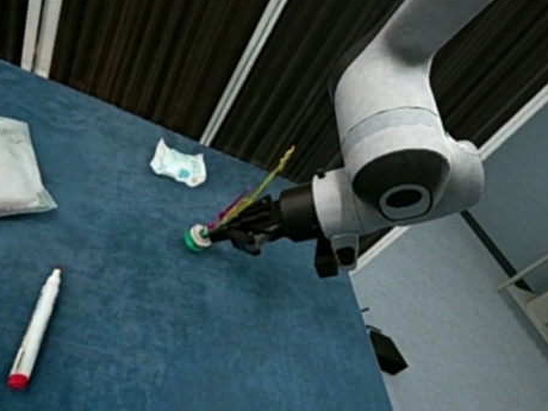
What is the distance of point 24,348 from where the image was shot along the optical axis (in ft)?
1.047

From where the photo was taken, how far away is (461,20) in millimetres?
330

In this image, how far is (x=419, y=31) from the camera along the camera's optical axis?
339 mm

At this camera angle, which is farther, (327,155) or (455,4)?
(327,155)

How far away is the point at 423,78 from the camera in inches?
14.63

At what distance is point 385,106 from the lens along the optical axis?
1.132ft

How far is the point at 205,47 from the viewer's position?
92.2 centimetres

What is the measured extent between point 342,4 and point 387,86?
0.600 metres

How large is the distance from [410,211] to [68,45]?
0.811 metres

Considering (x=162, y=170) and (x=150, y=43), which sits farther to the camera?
(x=150, y=43)

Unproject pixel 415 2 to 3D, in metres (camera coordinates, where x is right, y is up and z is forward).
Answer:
(0.116, 0.169, 0.320)

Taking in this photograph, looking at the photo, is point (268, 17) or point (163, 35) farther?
point (268, 17)

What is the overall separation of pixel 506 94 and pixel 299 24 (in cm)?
47.5

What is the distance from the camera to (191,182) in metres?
0.656

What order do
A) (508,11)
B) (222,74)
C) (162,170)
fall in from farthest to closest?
(222,74) → (508,11) → (162,170)

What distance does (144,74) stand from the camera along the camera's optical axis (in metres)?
0.908

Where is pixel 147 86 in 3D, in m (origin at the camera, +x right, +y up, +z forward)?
(-0.330, 0.307, 0.932)

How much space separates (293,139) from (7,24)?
0.688m

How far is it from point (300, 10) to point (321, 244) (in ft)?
2.116

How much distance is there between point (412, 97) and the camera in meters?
0.348

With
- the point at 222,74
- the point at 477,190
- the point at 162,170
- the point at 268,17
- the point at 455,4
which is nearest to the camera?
the point at 455,4

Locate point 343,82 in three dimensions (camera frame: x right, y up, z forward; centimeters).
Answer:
(7.1, 12.7, 38.8)

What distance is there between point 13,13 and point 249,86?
547 mm
